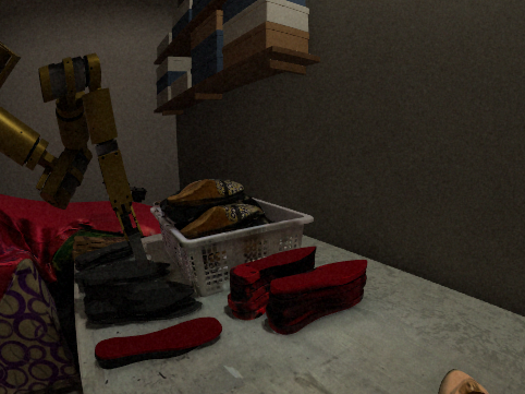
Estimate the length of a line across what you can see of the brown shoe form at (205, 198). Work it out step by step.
Actual size: about 6.9 cm
Edge pixels: (199, 181), (209, 208)
Size in pixels = sqrt((209 - 199)^2 + (208 - 181)^2) = 29 px
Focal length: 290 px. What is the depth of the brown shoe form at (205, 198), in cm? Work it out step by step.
Depth = focal length * actual size / size in pixels = 290 * 6.9 / 29 = 69.0 cm
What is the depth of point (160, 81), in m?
1.583
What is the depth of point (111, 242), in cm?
89.6
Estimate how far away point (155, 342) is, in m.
0.453
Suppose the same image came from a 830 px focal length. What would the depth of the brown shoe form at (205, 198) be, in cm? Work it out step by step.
Depth = focal length * actual size / size in pixels = 830 * 6.9 / 29 = 197.5 cm
